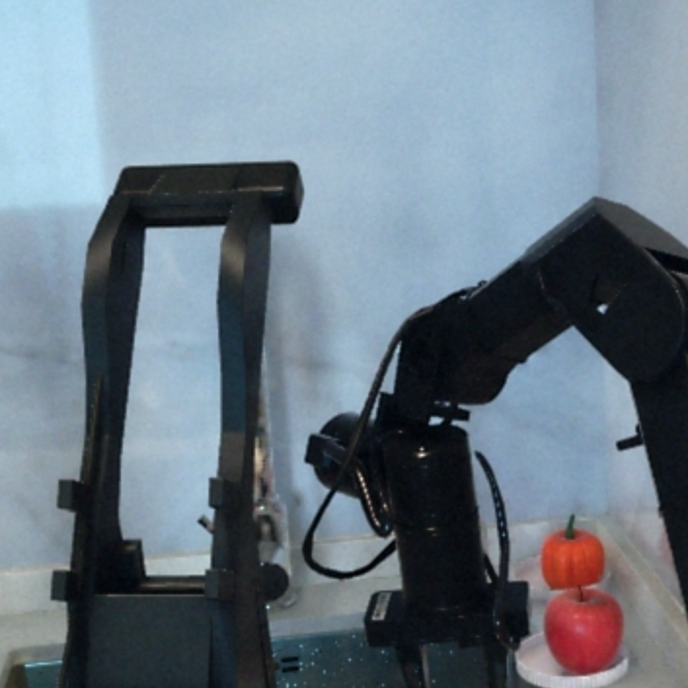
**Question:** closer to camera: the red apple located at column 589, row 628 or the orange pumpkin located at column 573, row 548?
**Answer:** red apple

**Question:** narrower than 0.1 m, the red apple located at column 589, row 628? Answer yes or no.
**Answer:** Yes

